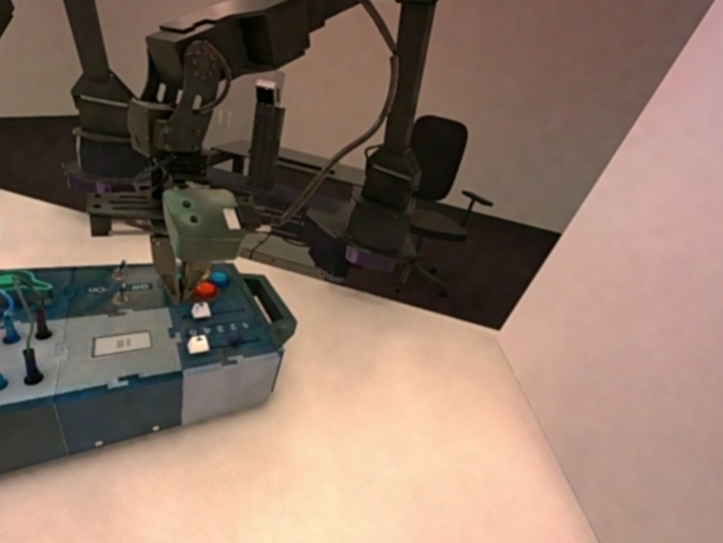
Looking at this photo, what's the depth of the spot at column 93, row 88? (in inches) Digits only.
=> 20.3
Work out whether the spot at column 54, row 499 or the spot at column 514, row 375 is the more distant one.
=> spot at column 514, row 375
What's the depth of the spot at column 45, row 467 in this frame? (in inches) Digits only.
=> 9.2
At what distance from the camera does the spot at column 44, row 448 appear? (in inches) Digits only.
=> 8.9
